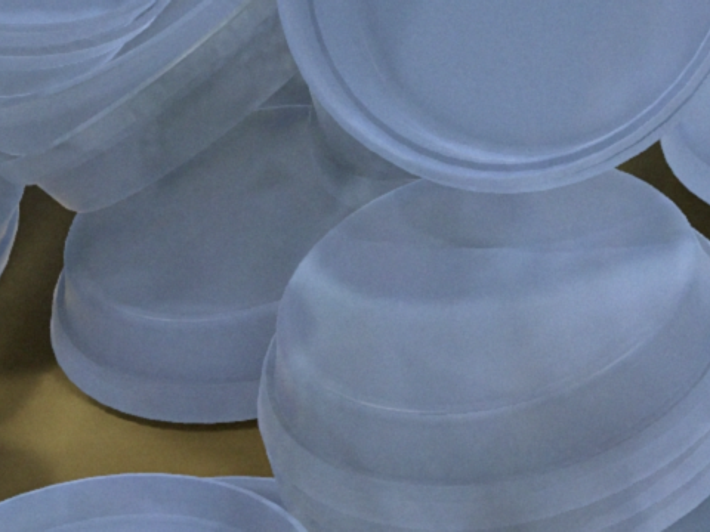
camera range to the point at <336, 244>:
58 centimetres
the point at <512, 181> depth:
57 centimetres
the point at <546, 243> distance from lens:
57 centimetres
